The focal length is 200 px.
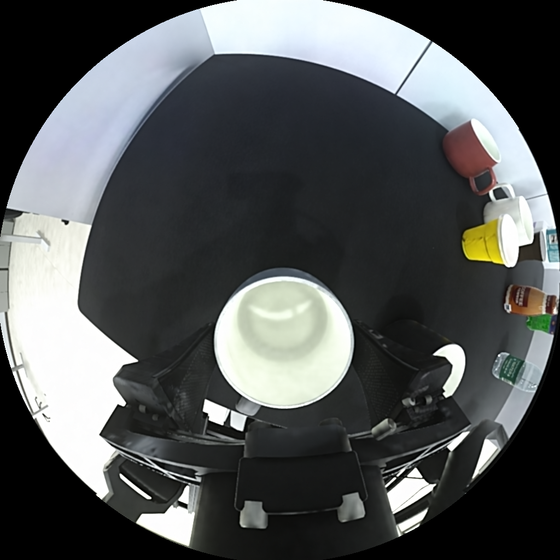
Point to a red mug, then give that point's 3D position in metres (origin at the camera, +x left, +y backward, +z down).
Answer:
[461, 157], at (-0.288, -0.166, -0.194)

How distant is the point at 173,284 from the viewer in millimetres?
217

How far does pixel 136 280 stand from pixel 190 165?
17.1 centimetres

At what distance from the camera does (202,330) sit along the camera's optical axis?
103 millimetres

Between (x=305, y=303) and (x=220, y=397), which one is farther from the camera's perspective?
(x=220, y=397)

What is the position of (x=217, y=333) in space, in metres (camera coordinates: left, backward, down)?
(0.034, -0.100, 0.029)

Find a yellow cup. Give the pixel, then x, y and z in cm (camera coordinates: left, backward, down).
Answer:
[482, 243], at (-28.7, -16.5, -5.2)

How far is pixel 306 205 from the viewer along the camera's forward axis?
8.34 inches

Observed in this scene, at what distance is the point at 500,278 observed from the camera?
0.21 m

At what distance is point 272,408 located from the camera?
22.3 centimetres

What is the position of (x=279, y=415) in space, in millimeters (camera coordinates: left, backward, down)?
(1, -224, 186)

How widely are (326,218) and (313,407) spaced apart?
24.4 cm

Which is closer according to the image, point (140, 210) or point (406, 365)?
point (406, 365)

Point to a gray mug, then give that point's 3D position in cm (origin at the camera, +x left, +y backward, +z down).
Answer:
(264, 359), at (1.5, -17.3, 7.5)

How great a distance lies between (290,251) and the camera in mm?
214

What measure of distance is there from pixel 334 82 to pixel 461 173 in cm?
26.7

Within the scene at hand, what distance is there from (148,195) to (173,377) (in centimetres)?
25.9

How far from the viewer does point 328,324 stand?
0.17 meters

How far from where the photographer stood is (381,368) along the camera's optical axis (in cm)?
7.6

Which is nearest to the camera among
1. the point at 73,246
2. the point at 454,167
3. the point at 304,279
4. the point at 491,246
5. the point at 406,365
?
the point at 406,365
